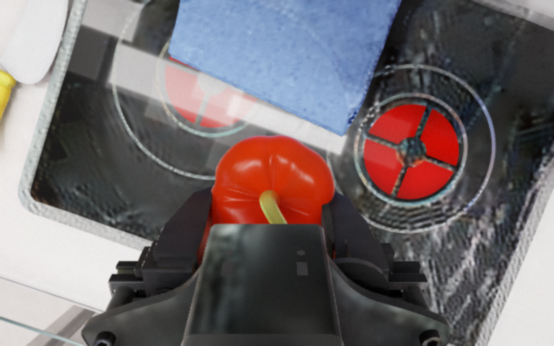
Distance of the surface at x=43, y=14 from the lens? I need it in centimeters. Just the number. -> 22.2
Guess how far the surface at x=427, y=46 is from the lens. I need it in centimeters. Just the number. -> 22.4
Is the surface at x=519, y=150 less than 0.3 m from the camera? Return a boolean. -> True
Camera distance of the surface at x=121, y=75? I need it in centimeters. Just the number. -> 22.6
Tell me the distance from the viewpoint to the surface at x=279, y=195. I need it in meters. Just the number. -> 0.158
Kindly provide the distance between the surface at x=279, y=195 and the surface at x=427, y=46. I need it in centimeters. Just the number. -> 12.7
